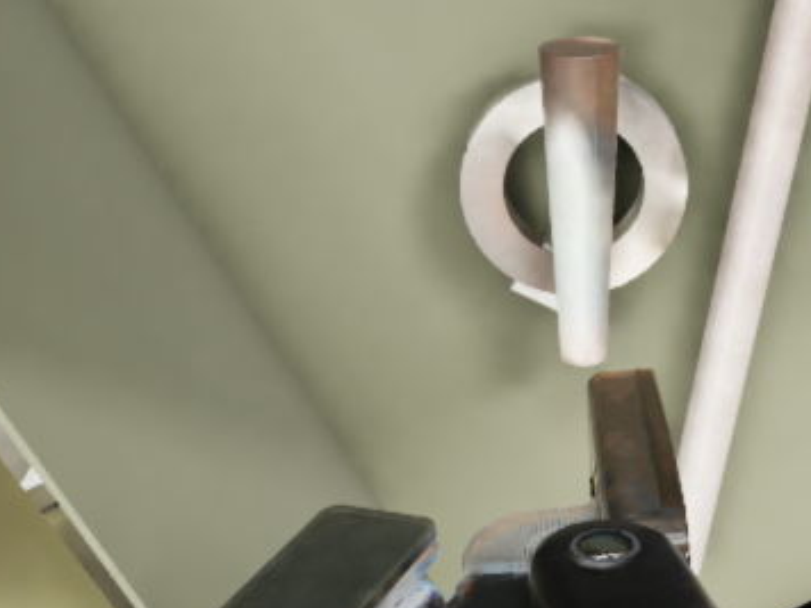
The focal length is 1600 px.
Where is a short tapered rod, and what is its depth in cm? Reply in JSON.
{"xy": [575, 78], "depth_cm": 42.9}
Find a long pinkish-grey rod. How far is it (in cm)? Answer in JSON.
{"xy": [768, 194], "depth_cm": 46.4}
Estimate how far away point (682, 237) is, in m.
0.49
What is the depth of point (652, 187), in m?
0.46
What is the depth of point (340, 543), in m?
0.12
